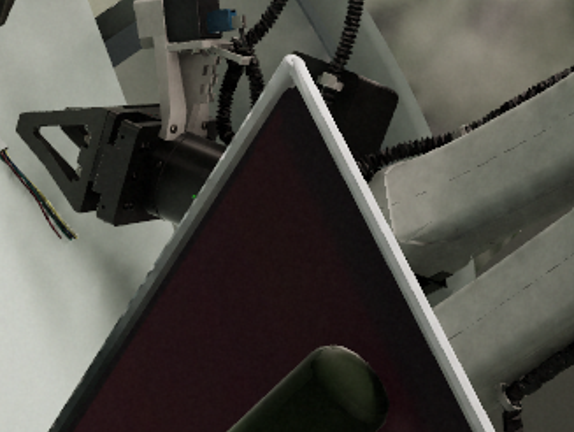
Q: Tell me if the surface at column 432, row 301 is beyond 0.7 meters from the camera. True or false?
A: true
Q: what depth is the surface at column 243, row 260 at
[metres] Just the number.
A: 0.645
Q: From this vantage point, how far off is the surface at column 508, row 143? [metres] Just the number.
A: 1.030
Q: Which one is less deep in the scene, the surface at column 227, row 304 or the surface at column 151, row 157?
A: surface at column 227, row 304
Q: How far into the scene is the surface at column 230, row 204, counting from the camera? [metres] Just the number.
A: 0.655
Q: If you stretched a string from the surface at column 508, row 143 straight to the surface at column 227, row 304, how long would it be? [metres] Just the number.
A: 0.409
